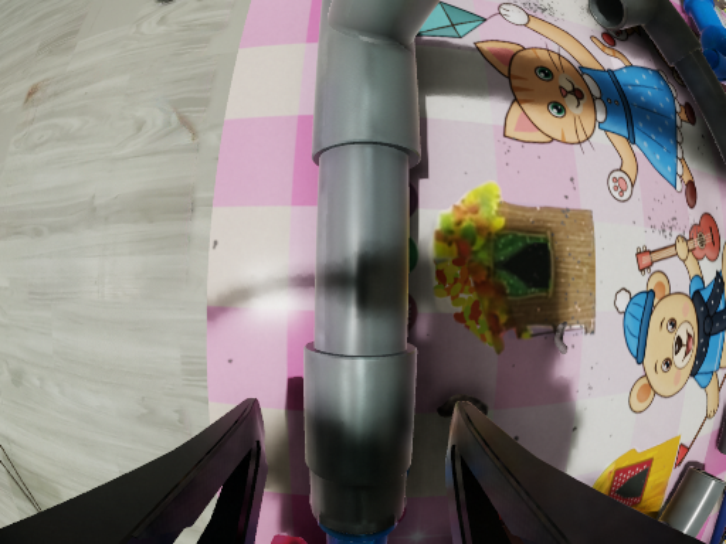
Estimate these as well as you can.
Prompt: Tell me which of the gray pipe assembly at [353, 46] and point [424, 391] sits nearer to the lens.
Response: gray pipe assembly at [353, 46]

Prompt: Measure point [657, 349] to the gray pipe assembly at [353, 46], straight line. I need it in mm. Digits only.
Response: 170

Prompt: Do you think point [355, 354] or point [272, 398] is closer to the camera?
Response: point [355, 354]

